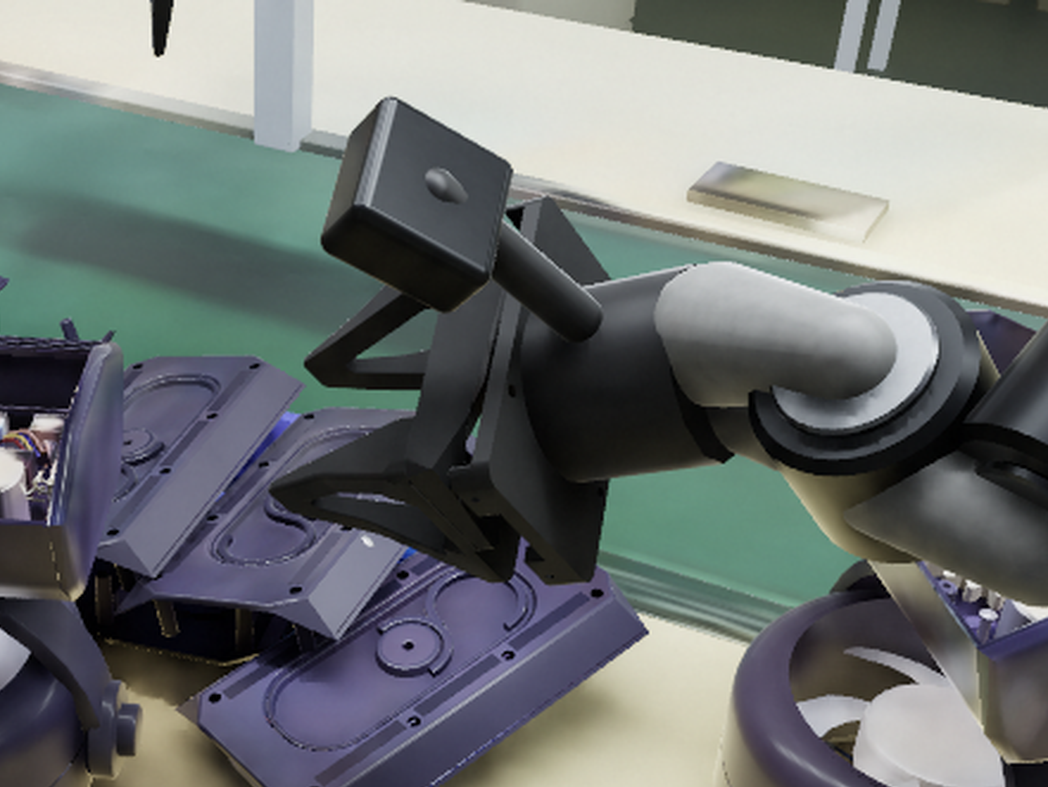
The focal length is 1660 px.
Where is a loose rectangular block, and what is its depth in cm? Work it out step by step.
Pixel: (830, 219)
Opposite edges: (696, 180), (878, 222)
Span in the image = √((878 − 696)² + (222 − 180)²) = 187 px
Actual span ≈ 12.9 cm
Depth = focal length × actual span ÷ span in the image = 1660 × 12.9 ÷ 187 = 114.5 cm
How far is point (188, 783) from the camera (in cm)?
67.3
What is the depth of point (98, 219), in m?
1.118
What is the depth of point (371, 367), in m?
0.555
